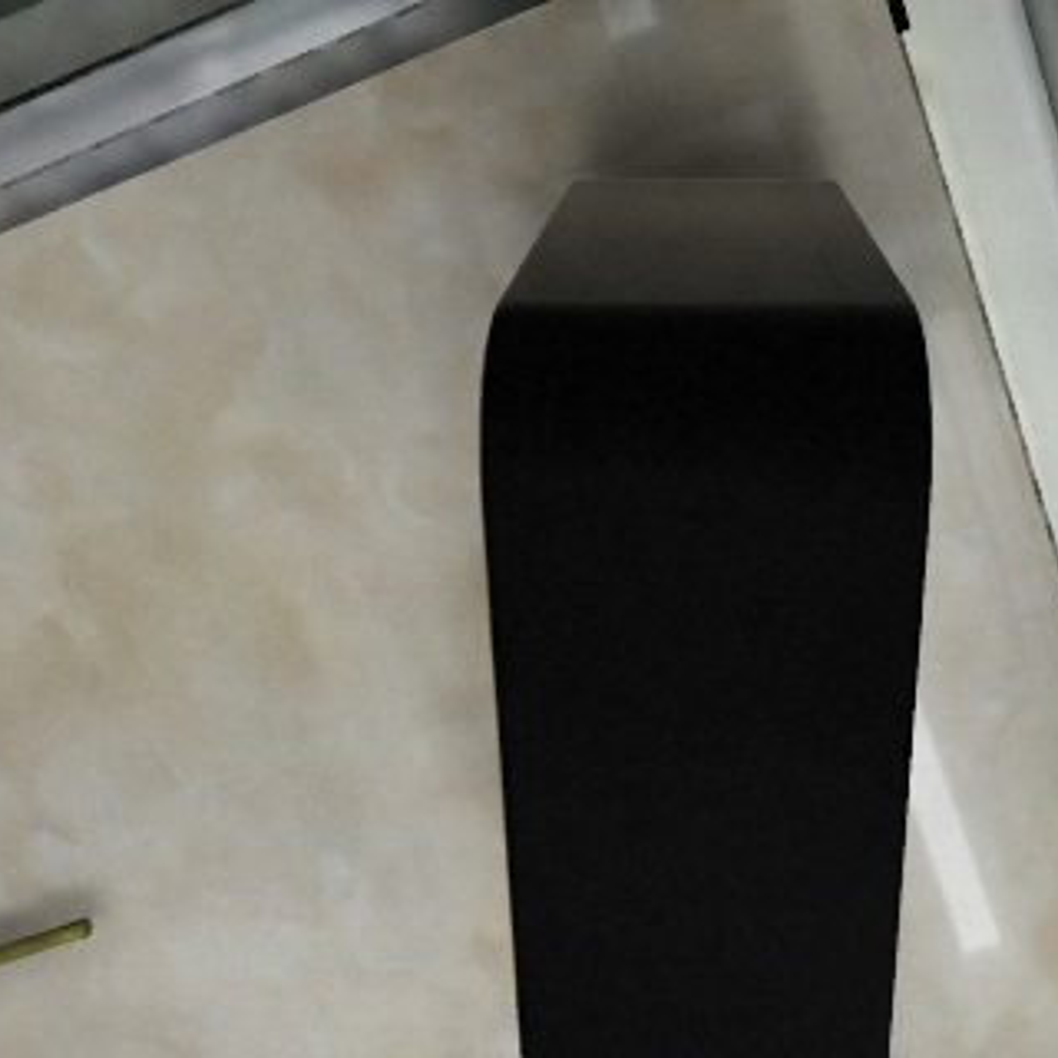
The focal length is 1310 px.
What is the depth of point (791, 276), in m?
0.137
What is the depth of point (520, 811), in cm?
13.1
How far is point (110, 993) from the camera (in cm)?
27.9
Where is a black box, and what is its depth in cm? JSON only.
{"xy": [629, 381], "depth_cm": 11.8}
